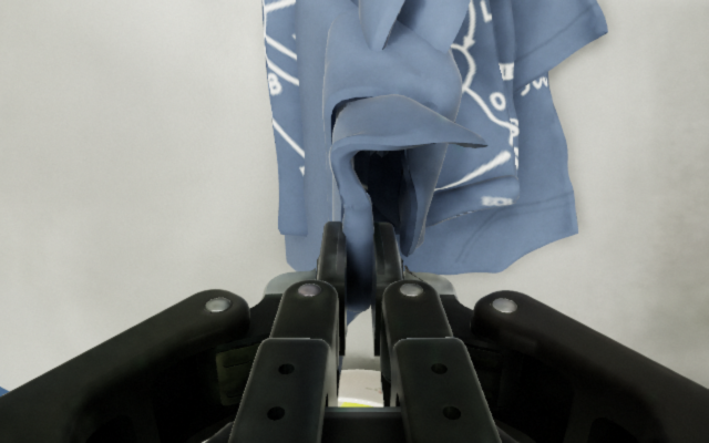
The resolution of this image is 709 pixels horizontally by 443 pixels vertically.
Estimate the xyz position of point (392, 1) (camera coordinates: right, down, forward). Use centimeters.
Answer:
(1.4, -7.9, 17.9)

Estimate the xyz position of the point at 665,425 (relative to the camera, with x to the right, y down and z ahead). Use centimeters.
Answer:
(4.5, 3.0, 7.3)

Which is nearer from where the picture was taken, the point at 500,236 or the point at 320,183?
the point at 320,183

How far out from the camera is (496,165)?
25.9cm

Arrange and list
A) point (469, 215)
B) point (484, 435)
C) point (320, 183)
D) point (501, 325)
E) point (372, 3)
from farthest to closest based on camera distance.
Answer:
point (469, 215)
point (320, 183)
point (372, 3)
point (501, 325)
point (484, 435)

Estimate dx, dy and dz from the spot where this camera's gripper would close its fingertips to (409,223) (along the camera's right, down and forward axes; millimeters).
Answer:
(22, -9, 55)

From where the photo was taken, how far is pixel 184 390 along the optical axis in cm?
10.5

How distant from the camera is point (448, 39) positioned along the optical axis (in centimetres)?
18.8

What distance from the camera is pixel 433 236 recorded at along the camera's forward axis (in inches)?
12.53

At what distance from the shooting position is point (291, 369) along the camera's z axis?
0.258 feet

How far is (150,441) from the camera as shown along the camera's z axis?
91mm

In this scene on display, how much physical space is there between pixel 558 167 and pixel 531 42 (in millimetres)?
71

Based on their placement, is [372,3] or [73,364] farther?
[372,3]

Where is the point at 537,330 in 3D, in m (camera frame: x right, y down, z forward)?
(0.034, 0.020, 0.093)

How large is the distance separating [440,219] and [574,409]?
170 millimetres

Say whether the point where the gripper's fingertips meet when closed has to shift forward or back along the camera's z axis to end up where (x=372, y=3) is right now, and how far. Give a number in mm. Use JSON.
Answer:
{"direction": "forward", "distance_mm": 33}

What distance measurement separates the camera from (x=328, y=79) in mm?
182

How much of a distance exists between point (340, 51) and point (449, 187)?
0.338 ft

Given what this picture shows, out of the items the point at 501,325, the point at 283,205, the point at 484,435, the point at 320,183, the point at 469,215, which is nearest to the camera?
the point at 484,435

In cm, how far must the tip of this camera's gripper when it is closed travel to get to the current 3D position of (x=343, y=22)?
10.1

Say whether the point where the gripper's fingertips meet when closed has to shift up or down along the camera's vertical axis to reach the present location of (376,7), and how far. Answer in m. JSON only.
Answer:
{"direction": "up", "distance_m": 0.088}

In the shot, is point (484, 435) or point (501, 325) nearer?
point (484, 435)

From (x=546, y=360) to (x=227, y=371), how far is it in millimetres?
61

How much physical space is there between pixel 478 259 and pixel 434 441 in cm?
26.1

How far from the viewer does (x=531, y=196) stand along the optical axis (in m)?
0.294

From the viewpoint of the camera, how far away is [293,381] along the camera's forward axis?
0.075 metres

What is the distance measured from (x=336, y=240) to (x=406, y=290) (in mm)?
34
